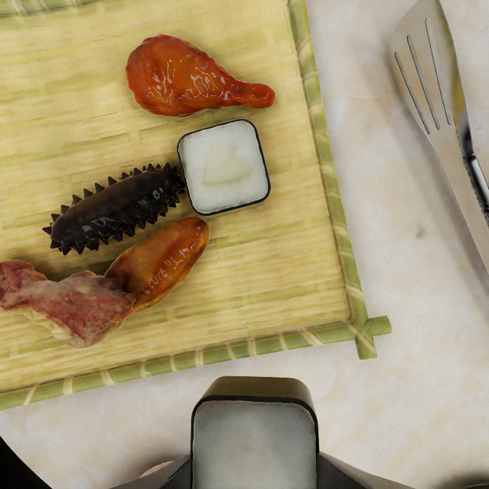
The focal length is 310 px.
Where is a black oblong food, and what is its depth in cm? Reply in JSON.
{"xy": [92, 211], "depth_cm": 14.9}
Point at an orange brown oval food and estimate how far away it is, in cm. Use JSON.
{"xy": [142, 279], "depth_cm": 15.3}
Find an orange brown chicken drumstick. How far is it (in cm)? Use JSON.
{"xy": [190, 74], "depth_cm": 14.9}
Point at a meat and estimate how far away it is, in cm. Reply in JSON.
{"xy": [100, 298], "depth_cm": 13.7}
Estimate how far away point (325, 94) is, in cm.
17.9
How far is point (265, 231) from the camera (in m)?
0.17
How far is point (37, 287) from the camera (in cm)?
14.6
